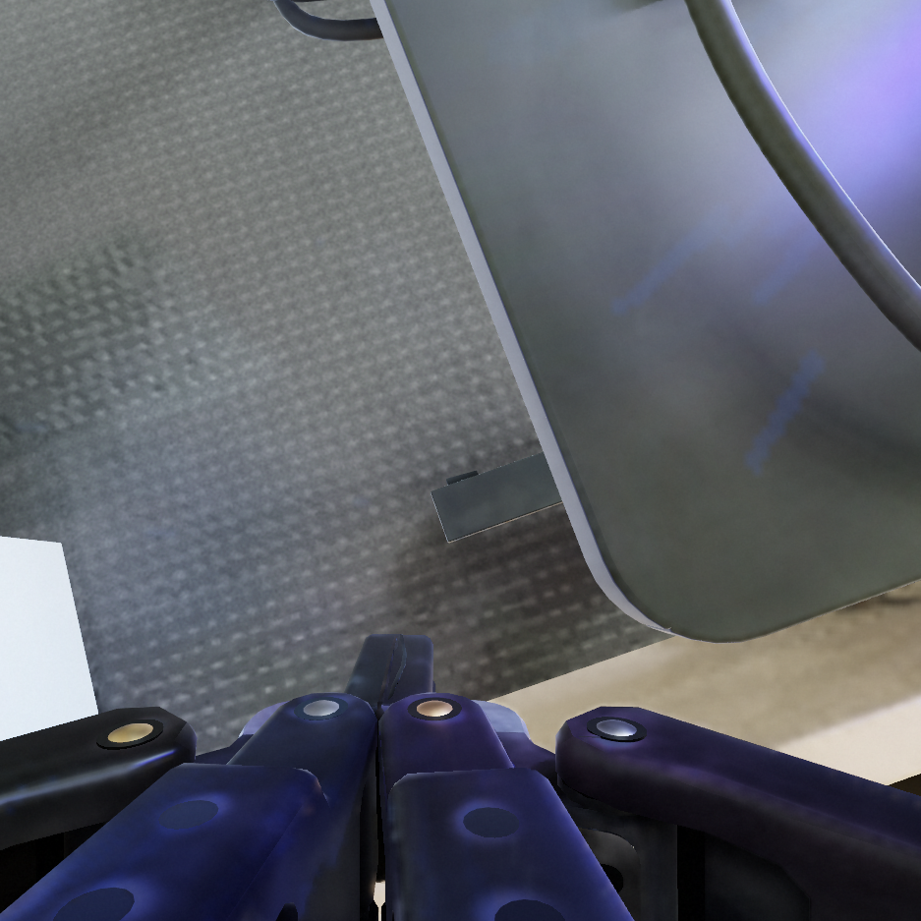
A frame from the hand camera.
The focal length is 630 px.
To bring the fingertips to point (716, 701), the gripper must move 7.8 centimeters right, 1.9 centimeters down and 4.6 centimeters forward.
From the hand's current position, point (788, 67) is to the right.
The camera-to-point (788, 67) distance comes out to 12.4 centimeters.
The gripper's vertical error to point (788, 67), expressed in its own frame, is 11.9 centimeters up.
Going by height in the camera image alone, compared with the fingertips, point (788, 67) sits higher.
